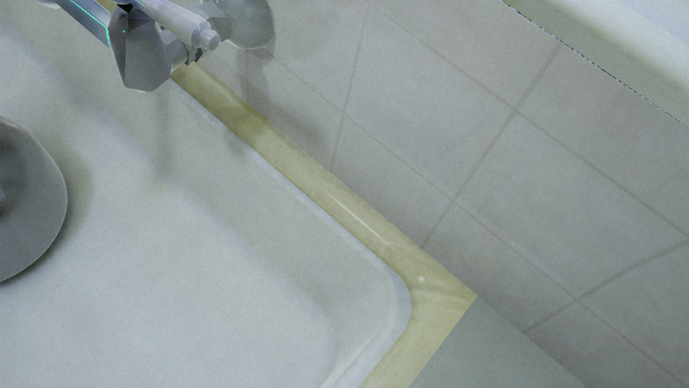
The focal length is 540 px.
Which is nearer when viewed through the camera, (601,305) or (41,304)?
(601,305)

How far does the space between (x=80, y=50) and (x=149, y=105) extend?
0.410ft

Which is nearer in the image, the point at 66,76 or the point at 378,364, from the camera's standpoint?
the point at 378,364

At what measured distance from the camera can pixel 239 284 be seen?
0.619 m

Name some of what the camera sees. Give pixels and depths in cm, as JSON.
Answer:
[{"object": "tap lever", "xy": [170, 18], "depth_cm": 30.3}]

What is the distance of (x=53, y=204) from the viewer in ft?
1.922

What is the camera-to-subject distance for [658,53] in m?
0.234

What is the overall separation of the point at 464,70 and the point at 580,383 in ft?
0.947

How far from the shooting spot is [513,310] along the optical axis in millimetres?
440

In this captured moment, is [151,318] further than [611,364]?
Yes

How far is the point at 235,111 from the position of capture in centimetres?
52.4

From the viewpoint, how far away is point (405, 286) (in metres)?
0.478

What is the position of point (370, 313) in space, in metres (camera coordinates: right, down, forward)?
(0.025, 0.112, 0.508)

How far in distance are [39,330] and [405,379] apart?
397 millimetres

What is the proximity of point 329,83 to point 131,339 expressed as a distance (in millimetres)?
362

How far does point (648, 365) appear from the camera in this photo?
369 mm

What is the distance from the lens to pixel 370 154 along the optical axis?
1.426ft

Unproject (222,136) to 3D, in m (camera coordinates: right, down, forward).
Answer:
(-0.121, -0.057, 0.537)
